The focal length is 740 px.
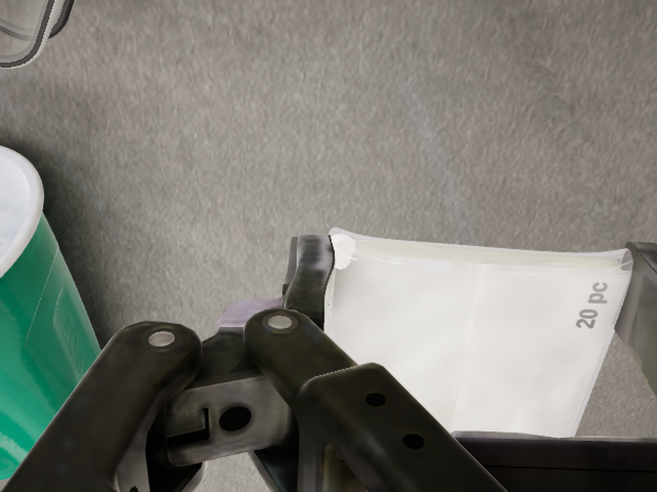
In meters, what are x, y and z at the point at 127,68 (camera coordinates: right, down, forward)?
(-0.071, -0.063, 0.263)

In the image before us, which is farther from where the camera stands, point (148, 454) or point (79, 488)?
point (148, 454)

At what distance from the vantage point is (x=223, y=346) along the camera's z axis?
12.5 centimetres

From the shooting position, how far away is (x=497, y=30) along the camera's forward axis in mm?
251

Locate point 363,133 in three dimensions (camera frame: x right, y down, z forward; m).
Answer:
(0.013, -0.042, 0.276)

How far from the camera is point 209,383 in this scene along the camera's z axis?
4.60 inches

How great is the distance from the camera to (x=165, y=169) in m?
0.29

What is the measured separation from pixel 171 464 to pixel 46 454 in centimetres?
3.2

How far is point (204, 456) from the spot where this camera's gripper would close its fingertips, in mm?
80

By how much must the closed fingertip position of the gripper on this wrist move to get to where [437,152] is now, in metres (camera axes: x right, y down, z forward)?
(0.008, -0.040, 0.106)

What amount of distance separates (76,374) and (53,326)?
0.106 ft

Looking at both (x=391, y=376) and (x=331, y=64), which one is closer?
(x=391, y=376)

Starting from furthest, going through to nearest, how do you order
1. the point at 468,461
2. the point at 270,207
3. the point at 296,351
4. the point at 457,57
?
1. the point at 270,207
2. the point at 457,57
3. the point at 296,351
4. the point at 468,461

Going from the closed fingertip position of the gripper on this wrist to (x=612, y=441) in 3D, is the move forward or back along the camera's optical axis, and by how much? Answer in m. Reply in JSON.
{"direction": "back", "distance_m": 0.072}

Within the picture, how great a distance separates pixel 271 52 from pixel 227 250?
8.8 centimetres

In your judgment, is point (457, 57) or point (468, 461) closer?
point (468, 461)

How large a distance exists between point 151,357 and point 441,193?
194mm

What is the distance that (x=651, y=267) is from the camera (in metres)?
0.15

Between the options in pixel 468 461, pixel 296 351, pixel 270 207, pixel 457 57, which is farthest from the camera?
pixel 270 207

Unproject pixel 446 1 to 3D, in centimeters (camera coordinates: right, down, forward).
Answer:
(3.9, -8.1, 24.6)

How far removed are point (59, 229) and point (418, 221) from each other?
14.6 centimetres

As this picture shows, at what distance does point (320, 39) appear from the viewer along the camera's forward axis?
0.26m

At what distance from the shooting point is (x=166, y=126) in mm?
276

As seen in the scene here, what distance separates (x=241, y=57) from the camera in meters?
0.26

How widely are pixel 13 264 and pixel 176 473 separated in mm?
142

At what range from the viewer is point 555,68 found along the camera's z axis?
253 mm

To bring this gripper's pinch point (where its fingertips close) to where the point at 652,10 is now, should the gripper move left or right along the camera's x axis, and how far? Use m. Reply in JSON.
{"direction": "right", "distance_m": 0.074}
